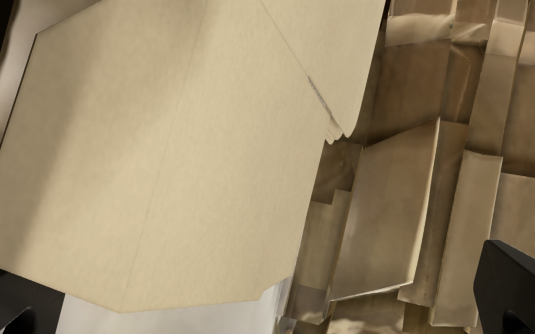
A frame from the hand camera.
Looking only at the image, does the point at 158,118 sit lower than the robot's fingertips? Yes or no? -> No.
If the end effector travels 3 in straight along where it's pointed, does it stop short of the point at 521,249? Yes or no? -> Yes.
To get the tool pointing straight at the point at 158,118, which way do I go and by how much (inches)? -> Left by 1.0 in, up by 1.0 in.
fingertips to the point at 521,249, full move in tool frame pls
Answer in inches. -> Right by 6.1 in, down by 5.5 in, forward by 6.8 in.
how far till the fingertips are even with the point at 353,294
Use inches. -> Approx. 6.3 in.
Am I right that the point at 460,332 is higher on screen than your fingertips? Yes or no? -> No.
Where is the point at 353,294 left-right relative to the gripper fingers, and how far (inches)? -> Right by 2.0 in.
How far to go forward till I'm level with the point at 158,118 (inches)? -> Approx. 0.7 in.
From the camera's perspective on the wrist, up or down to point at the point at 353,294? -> Down.
